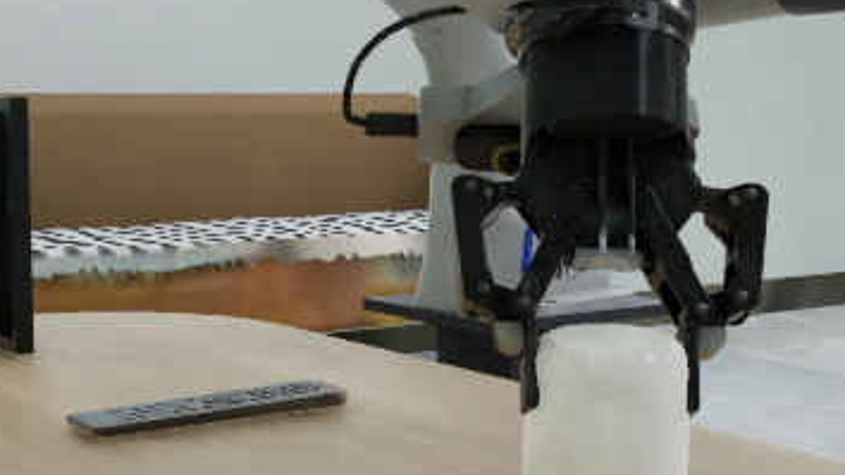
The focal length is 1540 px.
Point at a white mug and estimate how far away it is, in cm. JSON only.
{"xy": [628, 385], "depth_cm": 63.5}
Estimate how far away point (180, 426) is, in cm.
94.4
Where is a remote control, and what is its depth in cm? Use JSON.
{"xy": [223, 406], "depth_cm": 96.3}
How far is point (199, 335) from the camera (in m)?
1.311
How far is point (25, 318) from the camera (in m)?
1.211
